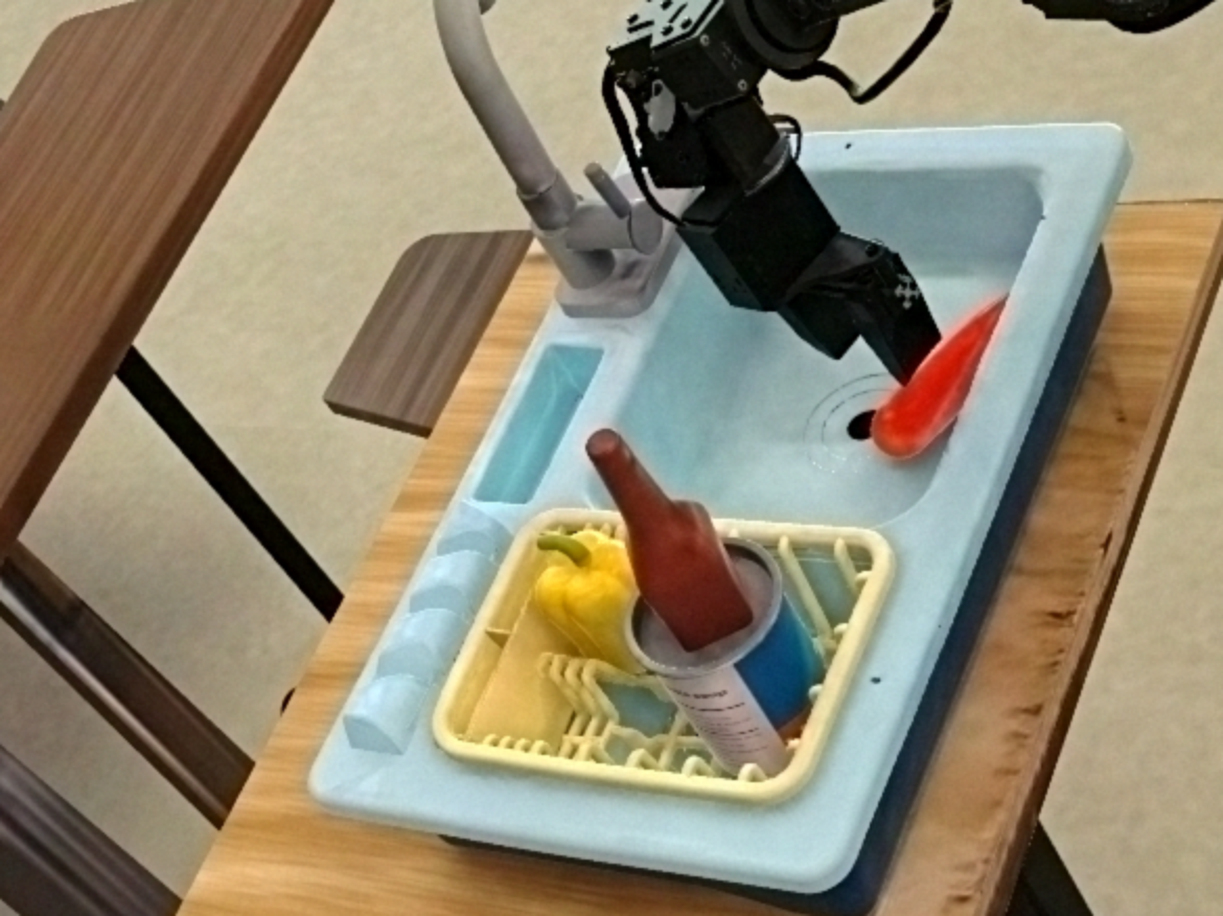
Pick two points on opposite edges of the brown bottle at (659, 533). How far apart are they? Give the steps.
True size ≈ 3.4 cm
Edge pixels: (627, 551), (706, 510)
Apparent size = √((706 − 627)² + (551 − 510)²) = 89 px
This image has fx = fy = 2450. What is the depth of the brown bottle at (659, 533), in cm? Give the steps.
Distance = focal length × true size / apparent size = 2450 × 3.4 / 89 = 93.6 cm
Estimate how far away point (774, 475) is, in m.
1.124
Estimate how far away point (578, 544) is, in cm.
102.0
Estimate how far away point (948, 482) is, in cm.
99.2
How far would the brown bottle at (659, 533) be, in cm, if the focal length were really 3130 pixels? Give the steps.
Distance = focal length × true size / apparent size = 3130 × 3.4 / 89 = 119.6 cm
